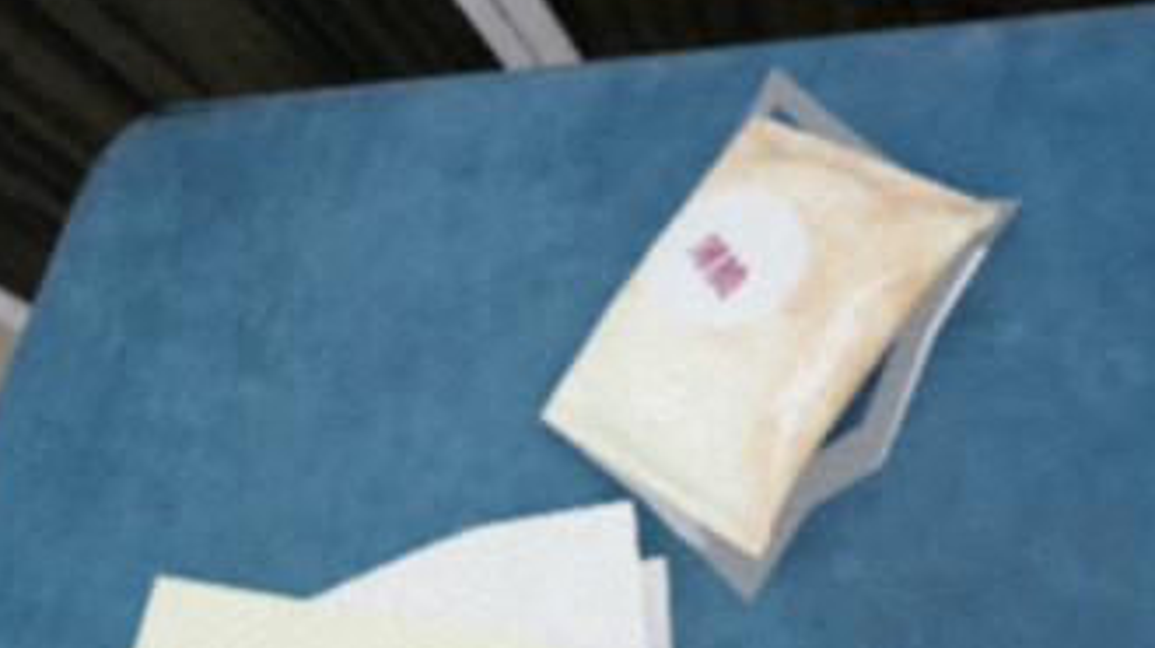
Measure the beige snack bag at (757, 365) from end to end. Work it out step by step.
Real span ≈ 13.4 cm
Edges: (658, 512), (894, 165)
Span in the image = √((894 - 658)² + (512 - 165)²) = 420 px
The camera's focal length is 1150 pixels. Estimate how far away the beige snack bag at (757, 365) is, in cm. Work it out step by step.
Distance = focal length · real span / span in the image = 1150 · 13.4 / 420 = 36.7 cm
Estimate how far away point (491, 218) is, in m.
0.447
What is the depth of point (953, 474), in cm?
33.5
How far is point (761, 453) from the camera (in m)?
0.339
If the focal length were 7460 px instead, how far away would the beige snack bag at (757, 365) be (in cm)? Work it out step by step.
Distance = focal length · real span / span in the image = 7460 · 13.4 / 420 = 238.0 cm
